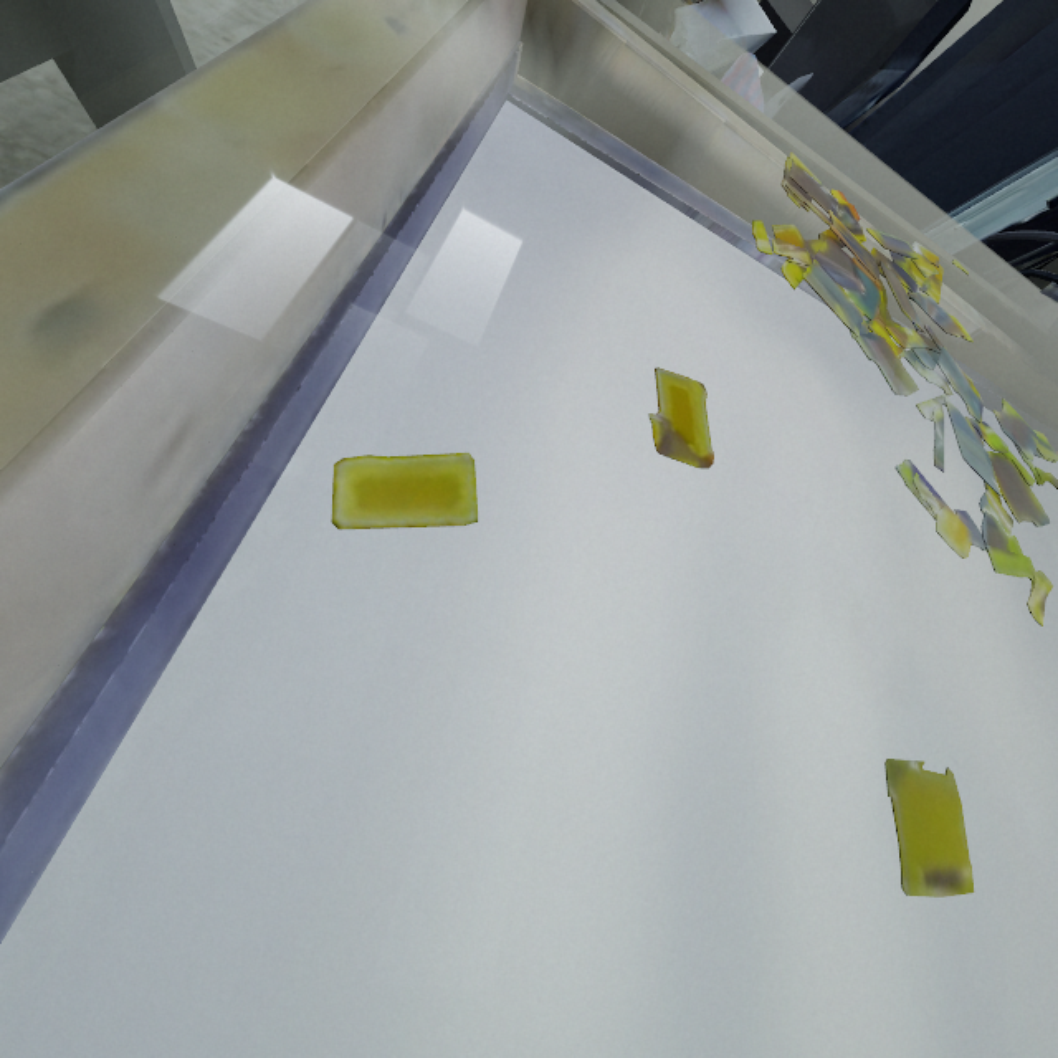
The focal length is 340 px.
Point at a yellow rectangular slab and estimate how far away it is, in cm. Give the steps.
Position in the image: (394, 485)
Opposite edges: (332, 492), (475, 489)
Span in pixels = sqrt((475 - 332)^2 + (492 - 489)^2) = 143 px
Real span ≈ 3.7 cm
Distance from the camera = focal length * real span / span in pixels = 340 * 3.7 / 143 = 8.8 cm
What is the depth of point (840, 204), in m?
0.243
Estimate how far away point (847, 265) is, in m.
0.217
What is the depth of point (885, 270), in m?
0.229
